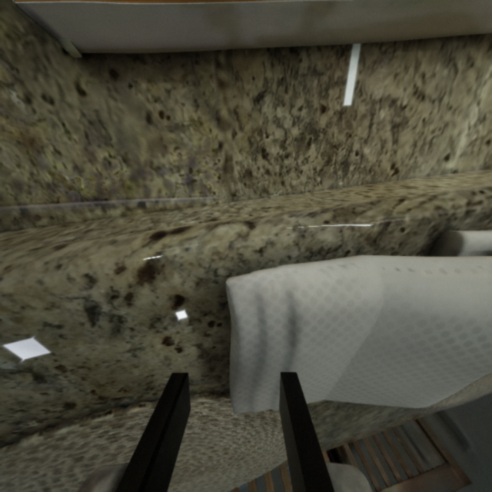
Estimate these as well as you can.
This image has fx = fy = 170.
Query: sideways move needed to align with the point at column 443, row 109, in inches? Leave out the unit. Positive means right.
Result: 9.1
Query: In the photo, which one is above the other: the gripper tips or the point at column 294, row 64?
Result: The point at column 294, row 64.
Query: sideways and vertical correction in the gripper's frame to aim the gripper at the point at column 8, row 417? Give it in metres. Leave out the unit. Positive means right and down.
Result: -0.155, 0.052
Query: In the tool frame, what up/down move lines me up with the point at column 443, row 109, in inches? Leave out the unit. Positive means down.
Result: -7.9
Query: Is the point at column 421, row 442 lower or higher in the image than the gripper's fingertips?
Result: Lower.
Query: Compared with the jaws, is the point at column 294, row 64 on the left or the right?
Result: right
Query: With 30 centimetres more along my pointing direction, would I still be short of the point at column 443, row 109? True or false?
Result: False.
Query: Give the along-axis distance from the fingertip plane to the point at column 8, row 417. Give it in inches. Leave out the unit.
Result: 1.0
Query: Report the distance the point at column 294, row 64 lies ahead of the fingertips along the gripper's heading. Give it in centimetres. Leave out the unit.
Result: 10.5
